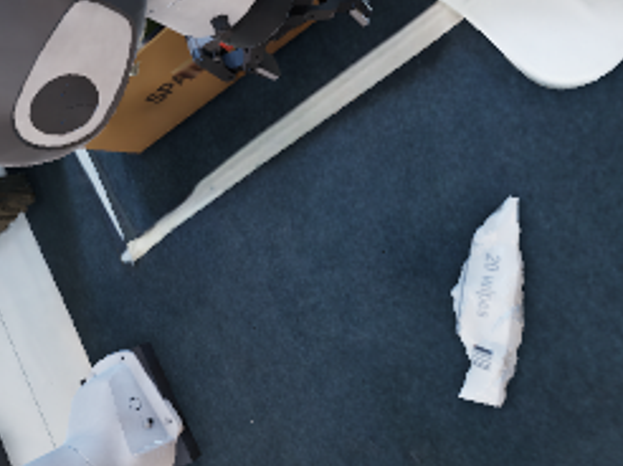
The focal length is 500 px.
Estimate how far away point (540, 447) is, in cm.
57.9
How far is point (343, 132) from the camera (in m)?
0.651
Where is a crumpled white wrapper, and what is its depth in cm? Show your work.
Location: (487, 302)
Endpoints: (487, 220), (487, 402)
Apparent size = 402 − 220 = 182 px
True size ≈ 21.2 cm
Depth = focal length × true size / apparent size = 500 × 21.2 / 182 = 58.2 cm
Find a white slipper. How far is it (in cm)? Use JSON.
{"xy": [555, 36], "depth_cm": 53.0}
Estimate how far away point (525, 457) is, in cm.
58.8
